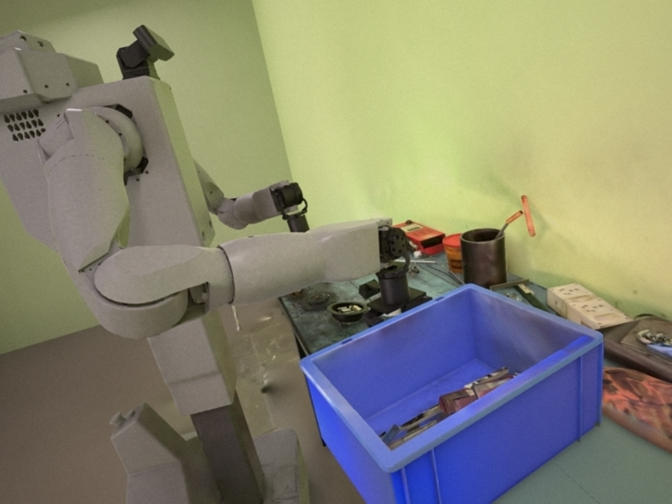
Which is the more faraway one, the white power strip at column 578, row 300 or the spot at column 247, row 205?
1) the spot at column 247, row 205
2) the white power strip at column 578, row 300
1
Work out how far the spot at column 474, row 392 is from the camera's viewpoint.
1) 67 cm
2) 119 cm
1
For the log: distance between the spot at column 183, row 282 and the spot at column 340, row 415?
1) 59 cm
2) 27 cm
2
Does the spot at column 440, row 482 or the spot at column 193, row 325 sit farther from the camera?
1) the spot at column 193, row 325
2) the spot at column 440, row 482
1
